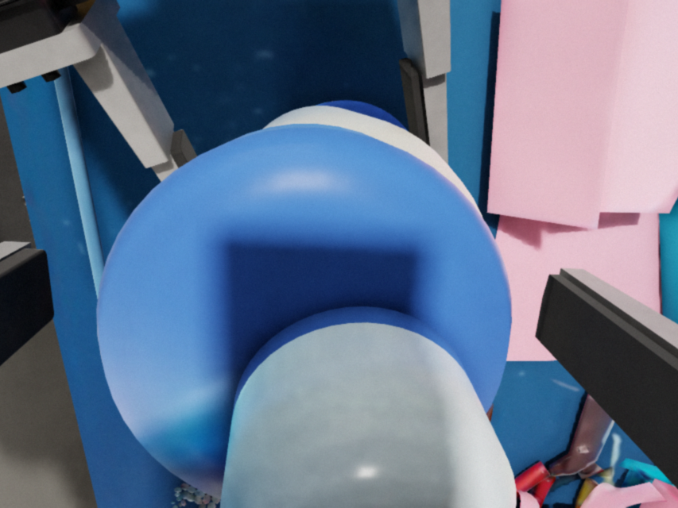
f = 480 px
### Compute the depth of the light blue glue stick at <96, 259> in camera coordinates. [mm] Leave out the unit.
258

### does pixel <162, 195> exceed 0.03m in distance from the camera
Yes.

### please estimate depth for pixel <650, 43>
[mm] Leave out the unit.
204

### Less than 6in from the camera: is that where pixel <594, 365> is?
Yes.

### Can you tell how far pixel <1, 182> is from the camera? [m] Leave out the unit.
0.590

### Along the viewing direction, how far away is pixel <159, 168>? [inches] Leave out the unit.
5.2

